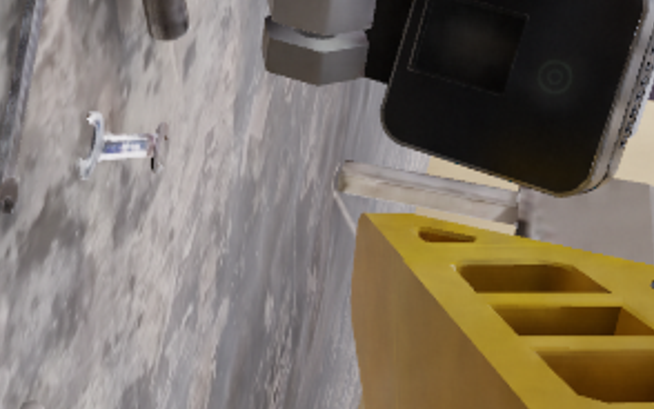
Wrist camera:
(1) Between the surface at 405,356 and the grey bolt seen at 303,30, how much farther out is the latter?
Solution: about 3.9cm
(2) Between the surface at 147,294 and the surface at 236,101, how much farther out is the latter?
Solution: about 17.9cm
(3) Between the surface at 474,112 and the surface at 352,210, how much farther out is the latter?
Solution: about 178.1cm
(4) Between the surface at 619,290 and the surface at 279,234, how much farther out is the latter?
Solution: about 127.5cm
(5) Give an estimate of the distance between the surface at 619,290 and the grey bolt seen at 303,30.
Solution: about 6.1cm
